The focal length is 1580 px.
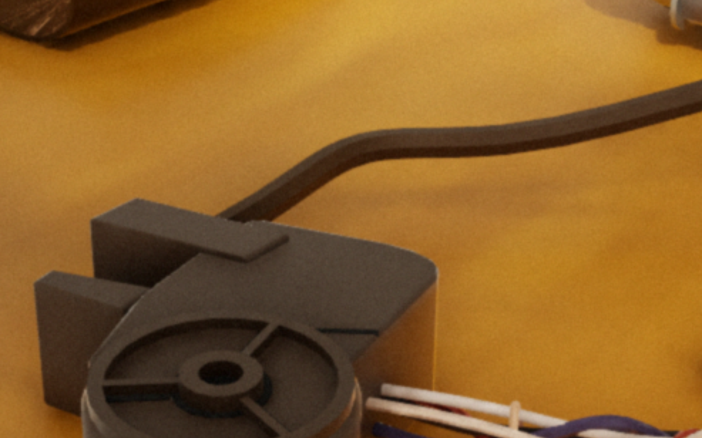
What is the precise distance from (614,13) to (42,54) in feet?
0.56

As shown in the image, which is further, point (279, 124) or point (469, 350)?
point (279, 124)

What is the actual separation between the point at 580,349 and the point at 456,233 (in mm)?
52

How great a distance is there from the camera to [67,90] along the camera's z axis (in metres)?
0.42

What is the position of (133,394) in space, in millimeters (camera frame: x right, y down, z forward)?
(-33, 27, 239)

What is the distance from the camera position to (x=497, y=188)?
372 millimetres

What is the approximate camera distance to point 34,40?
1.483 ft

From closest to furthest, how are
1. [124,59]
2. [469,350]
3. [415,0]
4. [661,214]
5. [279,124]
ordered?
[469,350] < [661,214] < [279,124] < [124,59] < [415,0]

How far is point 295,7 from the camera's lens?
48.4cm

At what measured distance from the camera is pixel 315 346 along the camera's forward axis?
0.823 feet

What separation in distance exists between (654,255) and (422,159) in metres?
0.07

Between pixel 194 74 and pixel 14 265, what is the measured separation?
11.4 centimetres

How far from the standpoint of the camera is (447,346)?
30.9cm

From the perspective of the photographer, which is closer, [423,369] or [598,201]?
[423,369]

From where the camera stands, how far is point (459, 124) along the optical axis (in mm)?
406

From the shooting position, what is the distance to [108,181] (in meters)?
0.37

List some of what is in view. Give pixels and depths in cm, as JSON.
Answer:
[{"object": "black cable", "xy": [489, 140], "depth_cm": 34.9}]

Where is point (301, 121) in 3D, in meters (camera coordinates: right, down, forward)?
(-0.013, -0.025, 0.406)
